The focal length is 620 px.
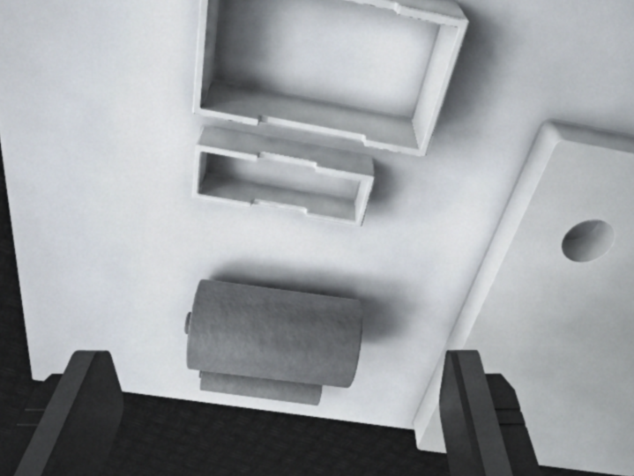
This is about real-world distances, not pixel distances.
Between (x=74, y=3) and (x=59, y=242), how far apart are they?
84mm

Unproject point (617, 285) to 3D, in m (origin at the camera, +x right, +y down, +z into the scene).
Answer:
(0.105, 0.016, 0.212)

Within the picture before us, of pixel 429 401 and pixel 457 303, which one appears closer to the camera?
pixel 457 303

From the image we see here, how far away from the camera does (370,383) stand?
260 millimetres

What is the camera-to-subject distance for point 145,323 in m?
0.243

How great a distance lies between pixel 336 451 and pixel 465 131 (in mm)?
175

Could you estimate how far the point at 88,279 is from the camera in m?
0.232

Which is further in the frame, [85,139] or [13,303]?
[13,303]

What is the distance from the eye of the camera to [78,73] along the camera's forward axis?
0.188m

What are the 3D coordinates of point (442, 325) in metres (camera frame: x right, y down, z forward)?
(0.050, 0.035, 0.241)

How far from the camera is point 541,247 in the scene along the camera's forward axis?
203 millimetres

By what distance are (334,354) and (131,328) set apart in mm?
88

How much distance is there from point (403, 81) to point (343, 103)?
0.019m

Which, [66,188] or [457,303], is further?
[457,303]

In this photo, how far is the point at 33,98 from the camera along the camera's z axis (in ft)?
0.633

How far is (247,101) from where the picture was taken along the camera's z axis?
0.181 metres

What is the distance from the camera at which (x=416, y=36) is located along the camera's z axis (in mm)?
180
